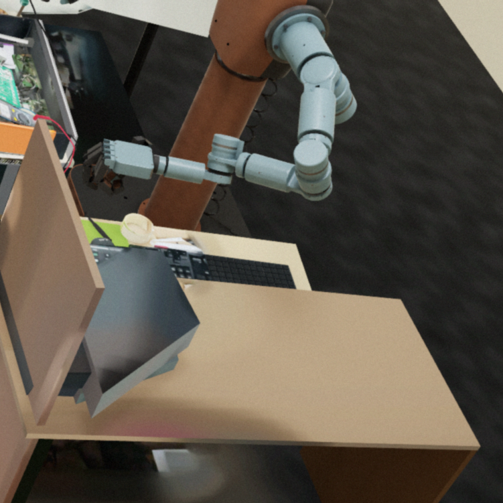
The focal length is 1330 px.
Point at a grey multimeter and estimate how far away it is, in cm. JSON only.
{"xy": [1, 112], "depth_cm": 323.7}
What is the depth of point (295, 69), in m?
3.22
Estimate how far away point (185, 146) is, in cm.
364.7
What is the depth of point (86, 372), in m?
2.67
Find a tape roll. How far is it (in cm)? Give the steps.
Position in the image: (138, 238)
Edge pixels: (122, 221), (151, 235)
Span in pixels = sqrt((151 - 122)**2 + (235 - 221)**2) = 32 px
True span ~ 7.7 cm
Depth = focal length * true span / span in pixels = 1330 * 7.7 / 32 = 320.0 cm
